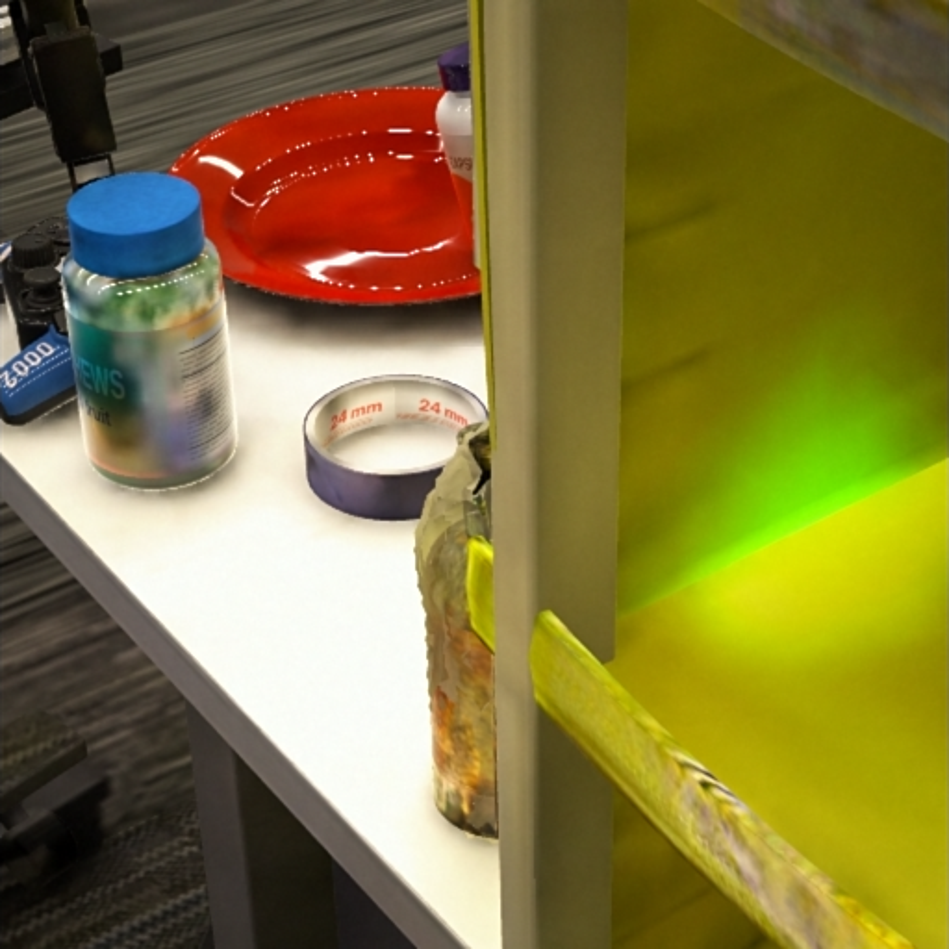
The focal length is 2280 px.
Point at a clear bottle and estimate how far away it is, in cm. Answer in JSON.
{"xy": [126, 392], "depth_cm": 102.7}
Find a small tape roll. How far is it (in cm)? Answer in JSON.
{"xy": [384, 401], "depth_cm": 109.7}
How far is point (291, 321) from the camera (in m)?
1.19
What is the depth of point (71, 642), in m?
2.15
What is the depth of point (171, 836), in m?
1.93
